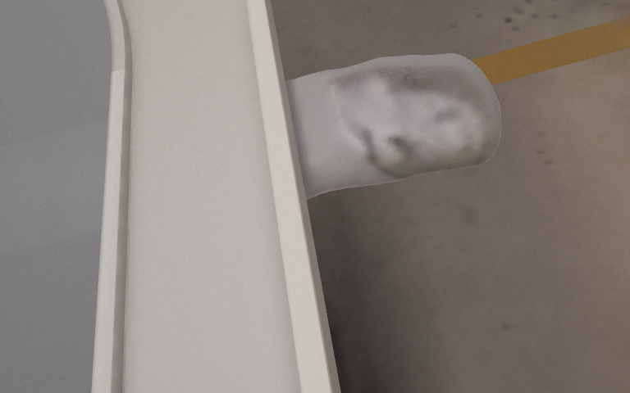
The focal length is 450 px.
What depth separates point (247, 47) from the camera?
317 millimetres

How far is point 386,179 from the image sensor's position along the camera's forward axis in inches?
11.94

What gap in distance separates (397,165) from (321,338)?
13.4cm

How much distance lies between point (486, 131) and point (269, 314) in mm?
174

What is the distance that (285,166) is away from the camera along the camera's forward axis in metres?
0.249

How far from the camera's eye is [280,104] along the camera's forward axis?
0.269 meters

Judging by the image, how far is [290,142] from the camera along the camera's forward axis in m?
0.268

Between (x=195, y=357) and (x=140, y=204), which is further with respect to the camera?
(x=140, y=204)

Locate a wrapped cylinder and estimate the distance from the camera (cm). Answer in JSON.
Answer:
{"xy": [381, 97], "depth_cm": 29.0}

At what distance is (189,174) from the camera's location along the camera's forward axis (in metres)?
0.278

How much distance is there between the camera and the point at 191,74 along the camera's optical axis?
31.5 centimetres

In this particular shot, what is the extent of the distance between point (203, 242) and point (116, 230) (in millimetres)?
51

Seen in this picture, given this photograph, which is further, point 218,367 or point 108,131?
point 108,131

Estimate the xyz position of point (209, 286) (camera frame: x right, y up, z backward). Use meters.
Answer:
(-0.057, -0.049, -0.242)

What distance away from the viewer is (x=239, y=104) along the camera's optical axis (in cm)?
29.6

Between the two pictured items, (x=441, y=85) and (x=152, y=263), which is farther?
(x=441, y=85)

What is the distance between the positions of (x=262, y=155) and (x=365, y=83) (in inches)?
3.43

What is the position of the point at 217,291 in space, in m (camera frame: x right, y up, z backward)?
(-0.052, -0.051, -0.240)
